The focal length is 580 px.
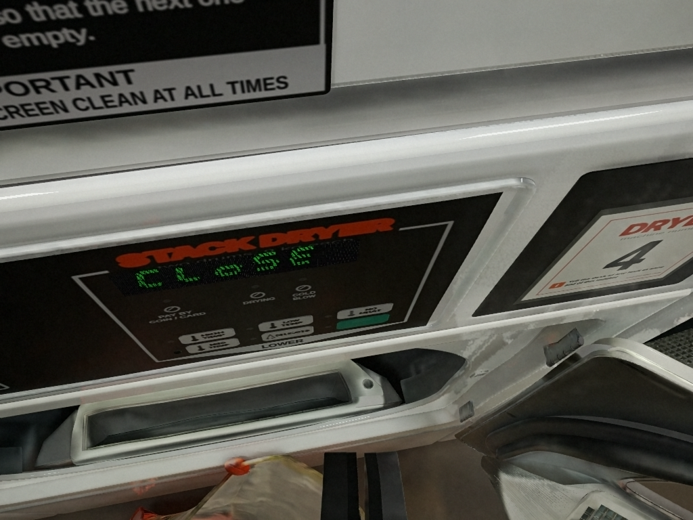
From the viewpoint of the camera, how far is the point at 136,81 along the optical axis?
10.6 centimetres

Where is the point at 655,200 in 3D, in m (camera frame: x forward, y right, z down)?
(0.204, 0.109, -0.021)

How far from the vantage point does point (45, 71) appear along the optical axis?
10.0 cm

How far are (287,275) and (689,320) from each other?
0.85 meters

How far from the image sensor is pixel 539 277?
0.26m

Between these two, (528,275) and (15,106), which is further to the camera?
(528,275)

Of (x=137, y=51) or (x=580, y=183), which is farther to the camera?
(x=580, y=183)

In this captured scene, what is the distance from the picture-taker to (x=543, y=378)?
449mm

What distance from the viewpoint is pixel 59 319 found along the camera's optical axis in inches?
7.99

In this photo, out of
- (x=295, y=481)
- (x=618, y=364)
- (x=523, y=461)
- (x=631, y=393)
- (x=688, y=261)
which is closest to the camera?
(x=688, y=261)

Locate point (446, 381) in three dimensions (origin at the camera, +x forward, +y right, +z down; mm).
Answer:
(643, 111, 135)

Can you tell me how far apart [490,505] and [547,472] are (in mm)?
514

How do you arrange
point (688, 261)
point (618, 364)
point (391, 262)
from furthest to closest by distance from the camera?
point (618, 364) > point (688, 261) > point (391, 262)

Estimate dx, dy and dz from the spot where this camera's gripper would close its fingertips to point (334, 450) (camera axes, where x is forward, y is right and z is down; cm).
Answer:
(71.9, -2.1, 22.8)

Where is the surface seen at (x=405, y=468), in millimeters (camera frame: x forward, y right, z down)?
(1155, 116, 414)

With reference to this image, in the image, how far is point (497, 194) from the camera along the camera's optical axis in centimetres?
17.7

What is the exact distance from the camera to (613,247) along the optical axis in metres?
0.24

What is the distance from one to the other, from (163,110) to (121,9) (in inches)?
0.99

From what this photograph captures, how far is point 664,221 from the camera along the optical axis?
0.730 feet

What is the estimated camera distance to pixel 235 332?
252 mm

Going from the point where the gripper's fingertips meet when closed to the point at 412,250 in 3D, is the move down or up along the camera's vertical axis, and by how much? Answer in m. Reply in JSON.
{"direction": "up", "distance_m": 0.054}

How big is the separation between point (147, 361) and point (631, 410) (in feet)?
1.11

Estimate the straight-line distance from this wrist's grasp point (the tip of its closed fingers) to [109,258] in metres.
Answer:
0.10

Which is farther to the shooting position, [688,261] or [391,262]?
[688,261]

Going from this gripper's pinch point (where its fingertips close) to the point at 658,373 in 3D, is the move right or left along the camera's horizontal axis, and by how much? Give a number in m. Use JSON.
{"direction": "right", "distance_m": 0.183}

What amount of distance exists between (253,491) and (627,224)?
0.76 metres

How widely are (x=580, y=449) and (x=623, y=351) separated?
16.5 centimetres
